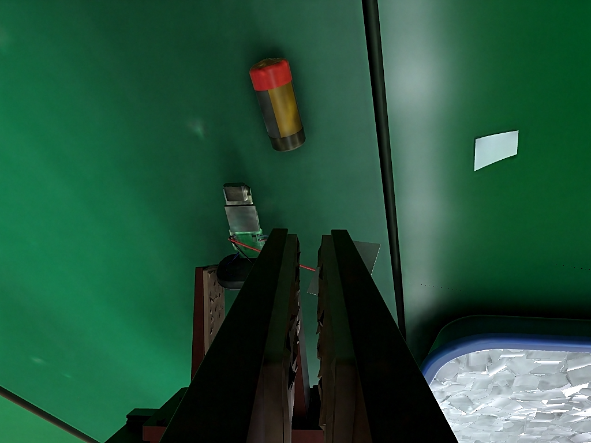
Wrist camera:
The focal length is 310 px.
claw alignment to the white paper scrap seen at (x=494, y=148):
86 millimetres right / 23 millimetres up
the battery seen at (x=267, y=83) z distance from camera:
120 millimetres
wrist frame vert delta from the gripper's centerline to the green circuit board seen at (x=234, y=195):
5 millimetres up
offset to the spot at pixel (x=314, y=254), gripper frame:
4 millimetres right / 45 millimetres down / 117 millimetres forward
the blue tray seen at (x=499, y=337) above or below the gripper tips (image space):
below
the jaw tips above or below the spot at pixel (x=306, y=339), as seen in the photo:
above
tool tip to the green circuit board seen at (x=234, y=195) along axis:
62 millimetres
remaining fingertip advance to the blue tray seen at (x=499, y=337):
94 millimetres
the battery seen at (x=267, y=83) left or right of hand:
left
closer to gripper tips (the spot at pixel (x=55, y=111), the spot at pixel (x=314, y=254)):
the spot at pixel (x=314, y=254)
